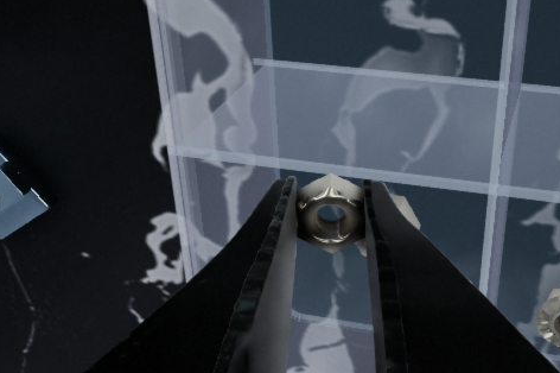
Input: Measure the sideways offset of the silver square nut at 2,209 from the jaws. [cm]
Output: 7.5 centimetres to the left
